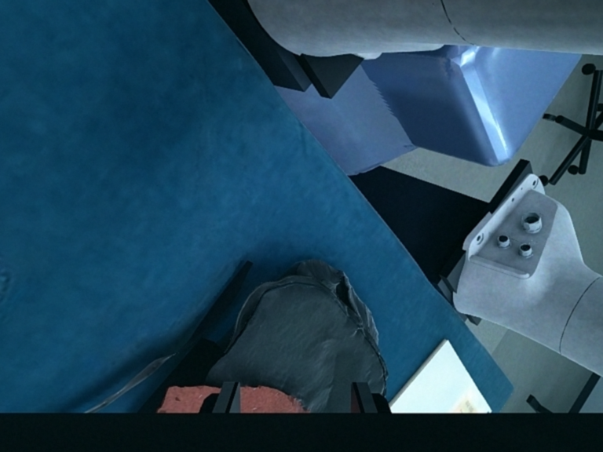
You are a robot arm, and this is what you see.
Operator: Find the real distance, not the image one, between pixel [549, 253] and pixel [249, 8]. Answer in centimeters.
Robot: 47.1 centimeters
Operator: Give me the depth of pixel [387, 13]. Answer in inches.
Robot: 9.5 inches.
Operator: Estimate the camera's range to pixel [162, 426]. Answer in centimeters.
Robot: It's about 4.6 centimeters away.
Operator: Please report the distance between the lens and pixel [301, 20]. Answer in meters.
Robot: 0.289 meters from the camera.
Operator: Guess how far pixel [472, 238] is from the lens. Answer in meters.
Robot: Roughly 0.595 meters from the viewpoint.
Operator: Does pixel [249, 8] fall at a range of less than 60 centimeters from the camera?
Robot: yes
